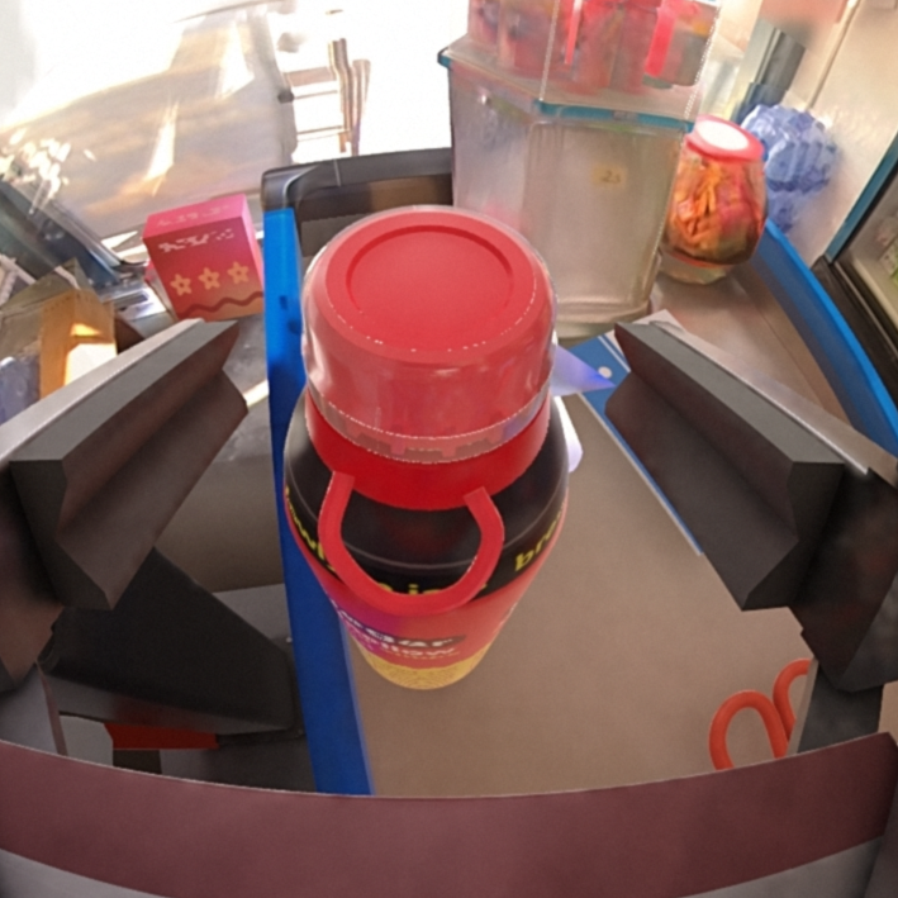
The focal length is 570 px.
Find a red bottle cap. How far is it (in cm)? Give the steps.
Position in the image: (466, 272)
Opposite edges: (325, 281), (534, 281)
Apparent span = 534 − 325 = 209 px
Actual span ≈ 3.7 cm
Distance = focal length × actual span ÷ apparent span = 570 × 3.7 ÷ 209 = 10.1 cm
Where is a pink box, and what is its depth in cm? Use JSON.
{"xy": [180, 248], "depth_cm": 121.9}
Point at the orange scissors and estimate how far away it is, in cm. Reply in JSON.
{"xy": [782, 722], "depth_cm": 30.7}
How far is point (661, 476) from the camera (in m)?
0.08
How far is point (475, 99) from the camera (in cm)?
34.8
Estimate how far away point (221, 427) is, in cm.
9.5
